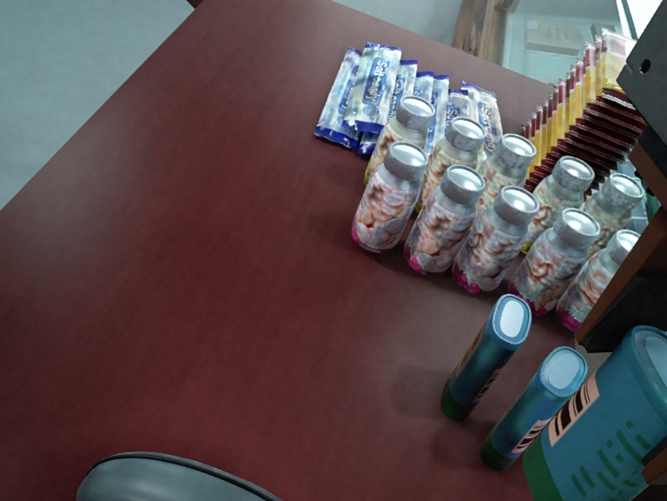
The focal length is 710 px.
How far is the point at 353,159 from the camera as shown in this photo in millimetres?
604

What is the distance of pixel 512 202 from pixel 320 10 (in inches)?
16.59

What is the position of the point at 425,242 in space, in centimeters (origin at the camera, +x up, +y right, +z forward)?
(0.6, 6.5, 49.9)

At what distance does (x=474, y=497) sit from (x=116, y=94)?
0.41 m

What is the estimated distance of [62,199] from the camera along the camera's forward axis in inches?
18.70

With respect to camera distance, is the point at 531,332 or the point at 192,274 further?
the point at 531,332

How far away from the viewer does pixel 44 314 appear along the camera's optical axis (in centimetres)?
40.6

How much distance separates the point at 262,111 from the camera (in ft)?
2.03

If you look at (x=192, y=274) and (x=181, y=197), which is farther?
(x=181, y=197)

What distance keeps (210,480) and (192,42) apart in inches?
19.04

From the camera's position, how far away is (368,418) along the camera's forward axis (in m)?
0.42

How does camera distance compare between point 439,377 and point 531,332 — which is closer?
point 439,377

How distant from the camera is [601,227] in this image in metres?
0.54

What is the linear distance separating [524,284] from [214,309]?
220 millimetres

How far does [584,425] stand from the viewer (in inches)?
9.60

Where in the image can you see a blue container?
[470, 387]

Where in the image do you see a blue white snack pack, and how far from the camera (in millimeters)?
(367,88), 660 millimeters

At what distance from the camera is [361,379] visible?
0.44m

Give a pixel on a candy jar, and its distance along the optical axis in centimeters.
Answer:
(380,192), 48.7 centimeters

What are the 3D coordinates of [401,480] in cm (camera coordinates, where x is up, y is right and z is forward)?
(-12.7, 3.8, 39.4)
